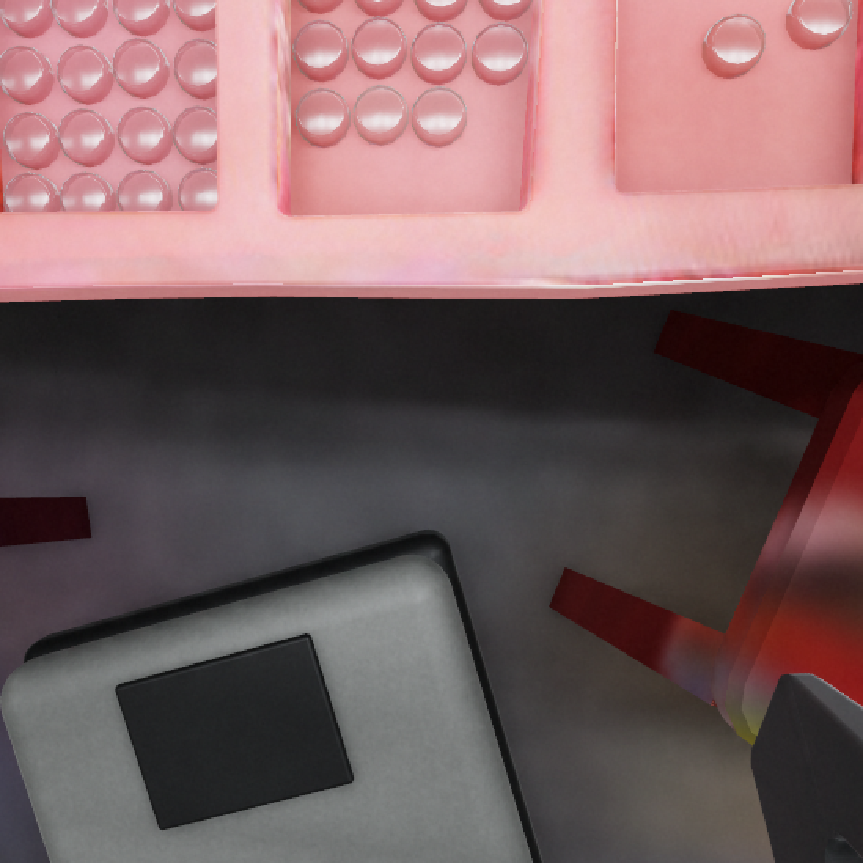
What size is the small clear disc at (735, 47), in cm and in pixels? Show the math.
Real size ≈ 1.4 cm
Edges: (707, 33), (760, 59)
Size in pixels = √((760 - 707)² + (59 - 33)²) = 59 px
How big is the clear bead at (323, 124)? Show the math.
Real size ≈ 1.4 cm
Edges: (323, 88), (323, 147)
Size in pixels = 147 - 88 = 59 px
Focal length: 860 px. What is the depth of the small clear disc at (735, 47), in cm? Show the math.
Distance from the camera = focal length × real size / size in pixels = 860 × 1.4 / 59 = 20.4 cm
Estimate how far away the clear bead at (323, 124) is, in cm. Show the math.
Distance from the camera = focal length × real size / size in pixels = 860 × 1.4 / 59 = 20.4 cm
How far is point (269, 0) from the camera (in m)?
0.20
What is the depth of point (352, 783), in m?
0.82
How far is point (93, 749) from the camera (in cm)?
84.0
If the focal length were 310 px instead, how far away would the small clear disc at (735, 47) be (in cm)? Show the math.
Distance from the camera = focal length × real size / size in pixels = 310 × 1.4 / 59 = 7.4 cm
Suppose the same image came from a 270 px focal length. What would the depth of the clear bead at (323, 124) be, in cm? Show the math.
Distance from the camera = focal length × real size / size in pixels = 270 × 1.4 / 59 = 6.4 cm
